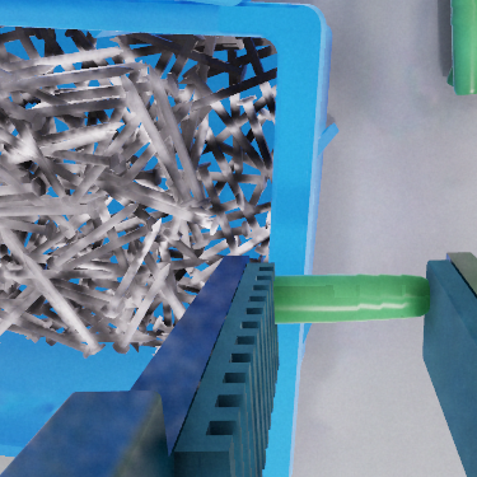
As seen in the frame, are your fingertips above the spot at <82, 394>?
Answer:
Yes.
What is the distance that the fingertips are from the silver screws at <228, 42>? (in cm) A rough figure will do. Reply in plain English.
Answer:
The silver screws at <228, 42> sits 7 cm from the gripper's fingertips.
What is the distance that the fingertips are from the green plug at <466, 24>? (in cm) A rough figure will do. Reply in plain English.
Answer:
The green plug at <466, 24> sits 7 cm from the gripper's fingertips.
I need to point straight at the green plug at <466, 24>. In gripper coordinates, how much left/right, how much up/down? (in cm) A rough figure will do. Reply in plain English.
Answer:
To line the gripper up with the green plug at <466, 24> in its own frame, it should move 2 cm to the right and 4 cm up.
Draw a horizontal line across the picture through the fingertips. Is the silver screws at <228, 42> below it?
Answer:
No.
